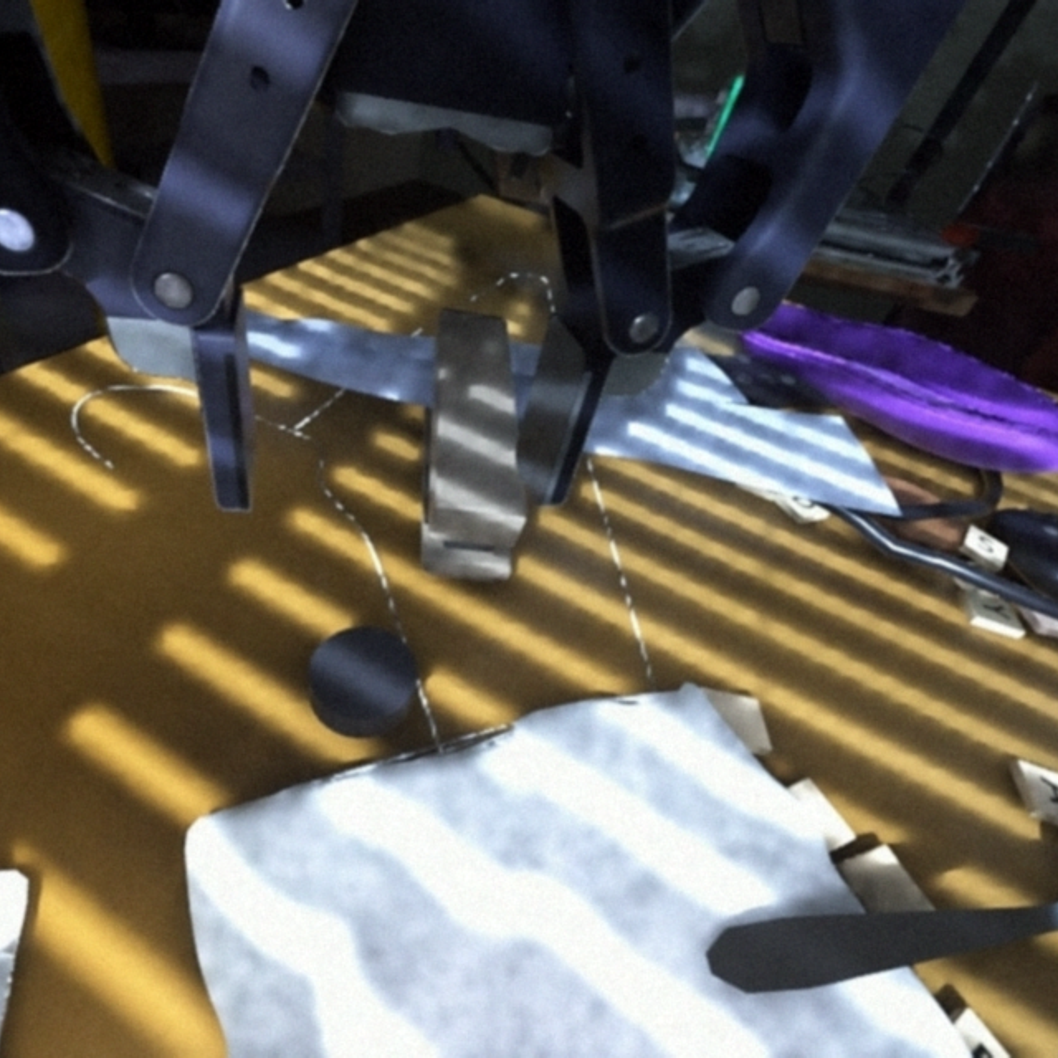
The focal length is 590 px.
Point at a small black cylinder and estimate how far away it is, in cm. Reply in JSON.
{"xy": [361, 696], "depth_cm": 16.2}
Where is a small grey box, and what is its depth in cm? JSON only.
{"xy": [455, 506], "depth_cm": 18.9}
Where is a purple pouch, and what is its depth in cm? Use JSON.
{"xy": [1014, 425], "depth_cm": 29.0}
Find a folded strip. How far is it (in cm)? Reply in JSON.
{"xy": [792, 465], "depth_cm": 28.3}
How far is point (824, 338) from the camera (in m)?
0.38
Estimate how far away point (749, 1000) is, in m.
0.13
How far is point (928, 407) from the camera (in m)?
0.31
